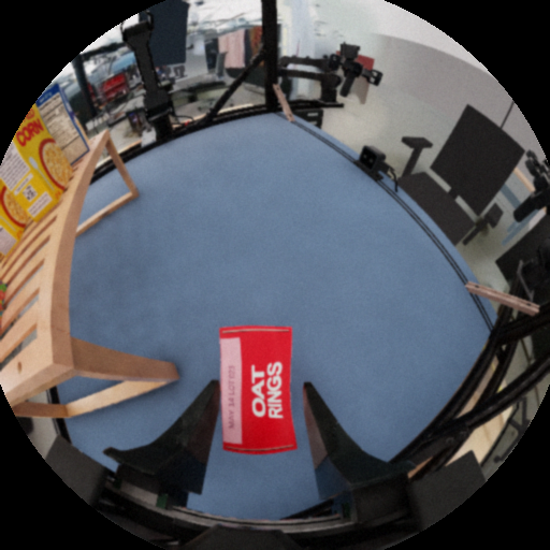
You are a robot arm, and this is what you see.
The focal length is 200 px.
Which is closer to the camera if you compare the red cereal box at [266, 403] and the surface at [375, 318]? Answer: Going with the red cereal box at [266, 403].
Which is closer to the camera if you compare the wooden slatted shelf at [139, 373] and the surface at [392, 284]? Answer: Going with the wooden slatted shelf at [139, 373].
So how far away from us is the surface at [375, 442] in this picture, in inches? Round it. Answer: 6 inches from the camera.
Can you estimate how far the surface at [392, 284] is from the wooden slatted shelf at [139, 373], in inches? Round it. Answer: Just about 12 inches.
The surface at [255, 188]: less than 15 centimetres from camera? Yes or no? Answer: no
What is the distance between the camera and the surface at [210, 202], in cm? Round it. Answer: I'd estimate 33 centimetres.
